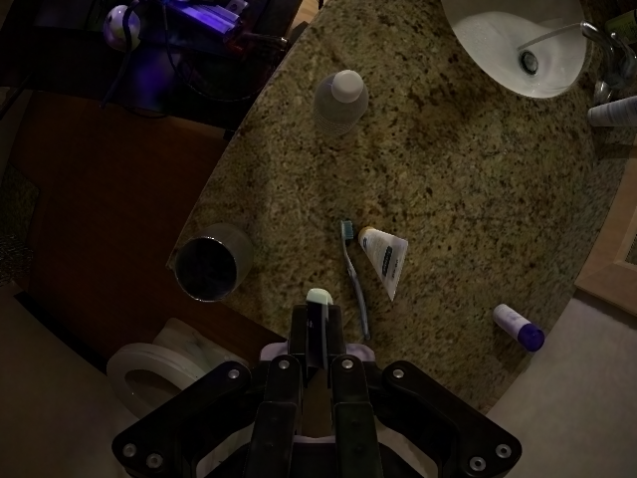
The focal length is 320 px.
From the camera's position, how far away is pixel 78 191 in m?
1.262

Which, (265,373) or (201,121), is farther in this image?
(201,121)

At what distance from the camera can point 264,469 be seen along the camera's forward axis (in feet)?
0.225

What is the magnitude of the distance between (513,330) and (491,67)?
517mm

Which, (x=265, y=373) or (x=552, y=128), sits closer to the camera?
(x=265, y=373)

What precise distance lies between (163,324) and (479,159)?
146.5cm

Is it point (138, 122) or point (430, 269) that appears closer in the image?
point (430, 269)

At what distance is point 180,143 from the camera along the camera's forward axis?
124.3 cm

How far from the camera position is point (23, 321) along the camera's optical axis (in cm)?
118.8

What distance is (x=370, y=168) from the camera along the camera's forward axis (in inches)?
17.34

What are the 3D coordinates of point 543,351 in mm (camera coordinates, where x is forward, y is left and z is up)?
(407, -359, -178)

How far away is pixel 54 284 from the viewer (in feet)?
4.408

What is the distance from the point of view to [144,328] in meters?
1.393

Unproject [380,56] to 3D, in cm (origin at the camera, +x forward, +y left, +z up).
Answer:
(41.0, -9.0, 26.3)

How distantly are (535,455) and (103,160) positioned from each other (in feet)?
5.684

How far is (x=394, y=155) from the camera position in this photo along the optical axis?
0.438 meters

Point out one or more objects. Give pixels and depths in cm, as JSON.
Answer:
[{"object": "faucet", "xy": [610, 75], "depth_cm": 37.2}, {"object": "silver container", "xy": [198, 273], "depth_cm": 41.7}, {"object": "white tube", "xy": [378, 247], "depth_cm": 35.9}]

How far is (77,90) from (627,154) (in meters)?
1.073
